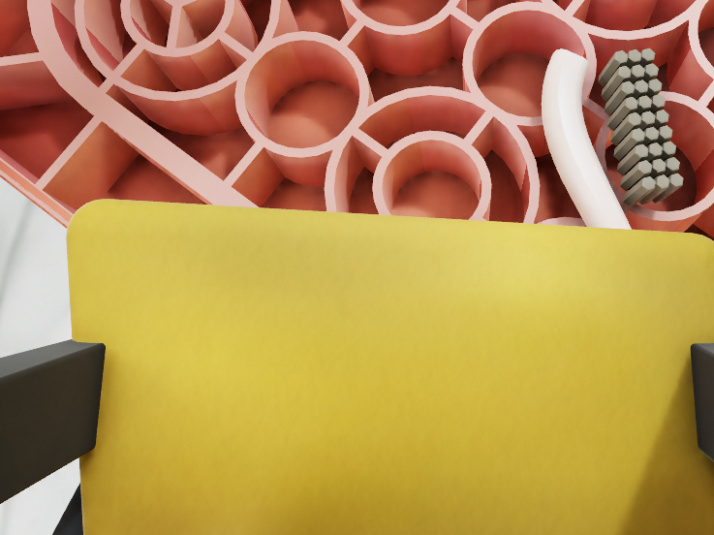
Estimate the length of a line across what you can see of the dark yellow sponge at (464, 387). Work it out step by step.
Actual size: about 5.7 cm
Edge pixels: (100, 394), (692, 383)
Size in pixels = sqrt((692 - 100)^2 + (394 - 383)^2) = 592 px
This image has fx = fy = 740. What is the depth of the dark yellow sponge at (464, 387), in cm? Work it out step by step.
Depth = focal length * actual size / size in pixels = 740 * 5.7 / 592 = 7.1 cm
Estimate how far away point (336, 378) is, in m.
0.072
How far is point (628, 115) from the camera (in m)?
0.151
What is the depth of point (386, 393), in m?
0.071
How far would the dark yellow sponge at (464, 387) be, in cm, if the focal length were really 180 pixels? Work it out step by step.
Depth = focal length * actual size / size in pixels = 180 * 5.7 / 592 = 1.7 cm
